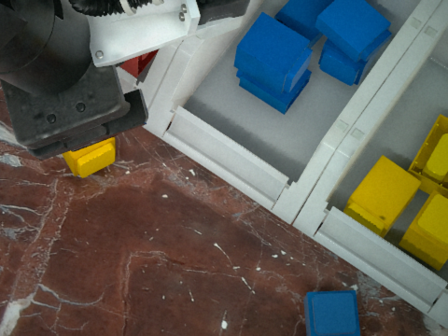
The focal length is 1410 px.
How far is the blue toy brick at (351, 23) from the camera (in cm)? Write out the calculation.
Physical span ~ 4.5 cm
Edge pixels: (330, 4), (379, 48)
Span in the image = sqrt((379 - 330)**2 + (48 - 4)**2) = 66 px
Distance from the camera = focal length * physical span / span in the image = 1410 * 4.5 / 66 = 96.1 cm
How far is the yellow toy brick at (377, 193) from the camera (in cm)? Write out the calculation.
Physical span ~ 3.2 cm
Edge pixels: (362, 182), (402, 211)
Span in the image = sqrt((402 - 362)**2 + (211 - 182)**2) = 49 px
Distance from the camera = focal length * physical span / span in the image = 1410 * 3.2 / 49 = 92.1 cm
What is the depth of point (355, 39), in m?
0.95
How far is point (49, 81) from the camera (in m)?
0.75
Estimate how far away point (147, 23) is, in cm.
76.8
